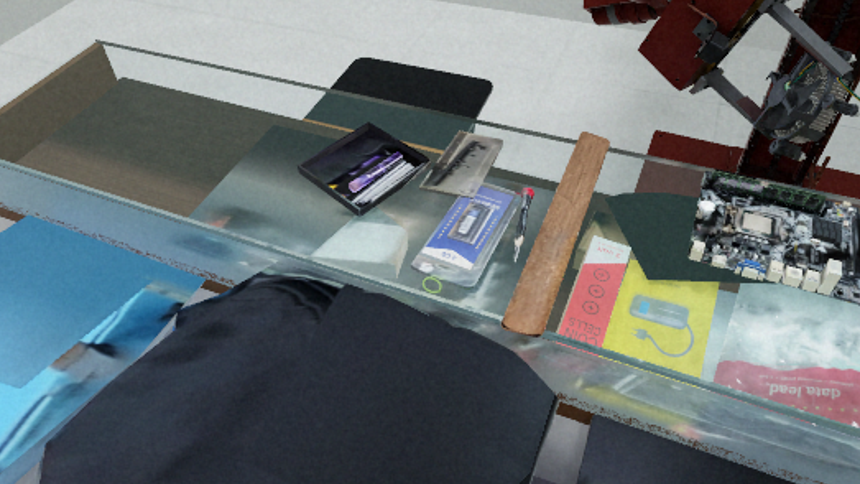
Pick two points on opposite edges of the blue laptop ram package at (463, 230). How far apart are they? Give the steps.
Actual span: about 8.1 cm
Edges: (442, 219), (494, 247)
Apparent span = sqrt((494 - 442)^2 + (247 - 219)^2) = 59 px
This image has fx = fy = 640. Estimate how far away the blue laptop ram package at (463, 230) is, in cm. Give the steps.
Depth = focal length * actual span / apparent span = 640 * 8.1 / 59 = 87.9 cm
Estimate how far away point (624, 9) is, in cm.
100.2
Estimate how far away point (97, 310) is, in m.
0.873
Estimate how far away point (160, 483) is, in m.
0.665
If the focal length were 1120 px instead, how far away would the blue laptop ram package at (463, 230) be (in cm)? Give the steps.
Depth = focal length * actual span / apparent span = 1120 * 8.1 / 59 = 153.8 cm
